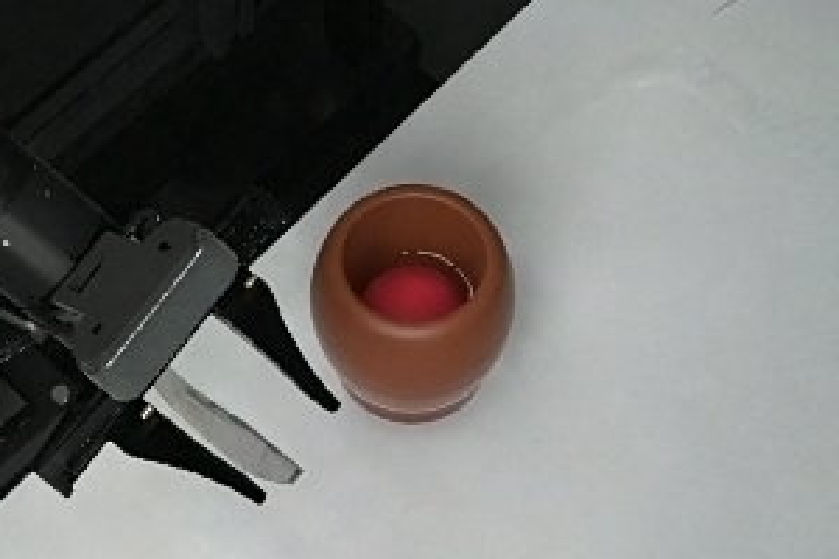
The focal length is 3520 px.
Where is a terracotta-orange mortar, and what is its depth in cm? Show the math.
Location: (401, 384)
Opposite edges: (311, 304), (517, 304)
Size in the image = 517 - 311 = 206 px
Real size: about 10.3 cm
Depth = focal length * real size / size in the image = 3520 * 10.3 / 206 = 176.0 cm
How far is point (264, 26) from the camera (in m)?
2.417
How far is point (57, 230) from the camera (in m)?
1.538
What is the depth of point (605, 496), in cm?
179.1
